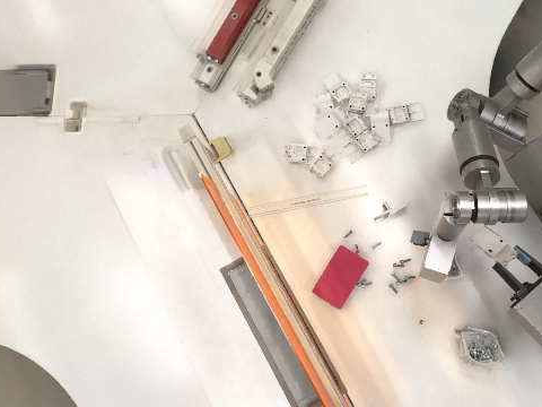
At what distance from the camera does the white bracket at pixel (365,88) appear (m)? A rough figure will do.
1.18 m
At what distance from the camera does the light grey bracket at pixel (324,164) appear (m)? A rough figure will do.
1.17 m
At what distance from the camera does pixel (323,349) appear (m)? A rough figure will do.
1.11 m
